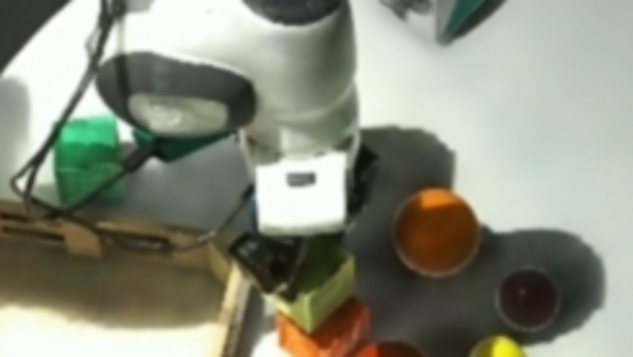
How much farther from the viewer is the orange fruit at (419, 234) than the spot at pixel (127, 50)? [meters] A rough figure will do. Answer: 0.3 metres
How far does the camera sit from the spot at pixel (269, 32)? [meters] A rough figure will do. Answer: 1.5 metres
The spot at pixel (502, 257) further away than the spot at pixel (275, 161)? (yes/no) Answer: Yes
Find the real distance, not the image one, between the spot at pixel (269, 32) and the orange fruit at (419, 234). [meters] A rough figure will do. Answer: 0.4 metres
If I'm looking through this camera, how far away is the spot at pixel (507, 104)? [meters] A rough figure will do. Answer: 2.0 metres
How far back from the lens is the spot at pixel (339, 130)? [meters] A rough figure will do. Answer: 1.6 metres
is the spot at pixel (365, 192) closer than 0.84 metres to the camera
(yes/no) Answer: No
